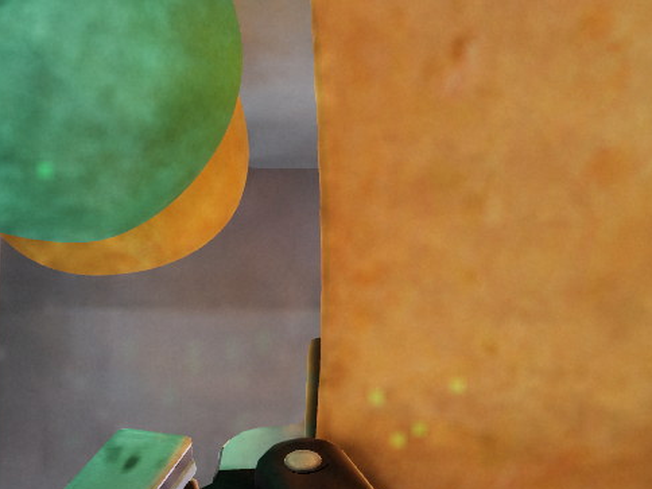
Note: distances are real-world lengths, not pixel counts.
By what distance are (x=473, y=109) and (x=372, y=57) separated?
0.015 metres

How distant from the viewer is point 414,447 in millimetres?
125

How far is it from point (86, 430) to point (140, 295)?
0.184ft

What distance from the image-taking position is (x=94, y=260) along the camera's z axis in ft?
0.758

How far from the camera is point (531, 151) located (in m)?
0.124

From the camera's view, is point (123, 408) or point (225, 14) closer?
point (225, 14)

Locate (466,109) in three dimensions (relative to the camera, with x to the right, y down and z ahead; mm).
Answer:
(18, -17, 126)

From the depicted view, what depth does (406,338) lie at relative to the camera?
12.4cm

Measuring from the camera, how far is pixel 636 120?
0.125 m

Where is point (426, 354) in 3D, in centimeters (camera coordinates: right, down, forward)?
(1.2, 1.4, 12.4)

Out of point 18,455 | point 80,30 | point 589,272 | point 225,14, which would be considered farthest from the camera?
point 18,455

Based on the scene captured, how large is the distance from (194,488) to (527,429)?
0.137 ft

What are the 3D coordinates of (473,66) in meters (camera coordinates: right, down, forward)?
(0.019, -0.023, 0.127)

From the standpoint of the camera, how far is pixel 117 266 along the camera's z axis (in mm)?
233

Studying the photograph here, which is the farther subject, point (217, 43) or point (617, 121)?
point (217, 43)

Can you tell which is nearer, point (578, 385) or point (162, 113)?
point (578, 385)

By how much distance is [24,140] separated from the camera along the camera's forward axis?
6.19 inches

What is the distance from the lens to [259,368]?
1.311 feet

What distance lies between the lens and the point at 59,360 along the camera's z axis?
1.298 ft

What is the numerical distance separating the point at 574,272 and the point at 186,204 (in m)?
0.120

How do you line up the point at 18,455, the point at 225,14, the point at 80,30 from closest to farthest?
the point at 80,30 < the point at 225,14 < the point at 18,455

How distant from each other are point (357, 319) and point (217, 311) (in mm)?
283

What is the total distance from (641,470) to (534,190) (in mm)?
38
